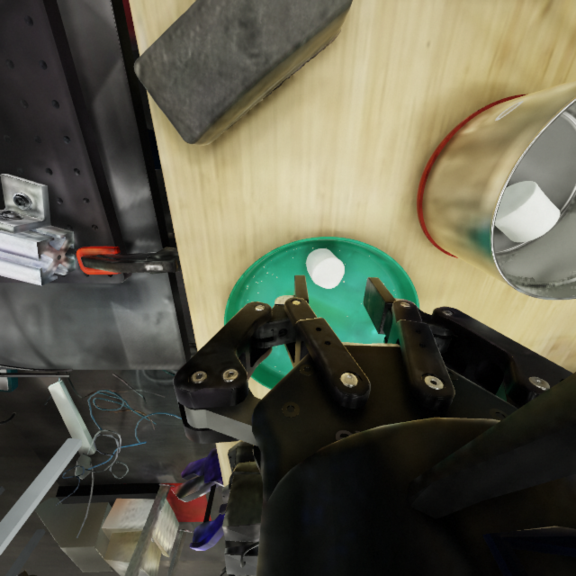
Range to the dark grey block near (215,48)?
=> From the viewpoint of this photo, the dark grey block near (215,48) is 139mm away.
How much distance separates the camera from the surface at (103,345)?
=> From the lens, the surface at (103,345) is about 325mm away.
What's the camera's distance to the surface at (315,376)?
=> The z-distance from the camera to the surface at (315,376) is 84mm.
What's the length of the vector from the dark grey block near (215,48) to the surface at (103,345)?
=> The straight-line distance between the dark grey block near (215,48) and the surface at (103,345) is 346mm.
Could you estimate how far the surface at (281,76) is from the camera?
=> From the lens, the surface at (281,76) is about 159mm away.
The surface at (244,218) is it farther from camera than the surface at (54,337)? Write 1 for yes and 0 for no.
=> 0
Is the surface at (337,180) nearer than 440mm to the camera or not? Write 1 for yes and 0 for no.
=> 1
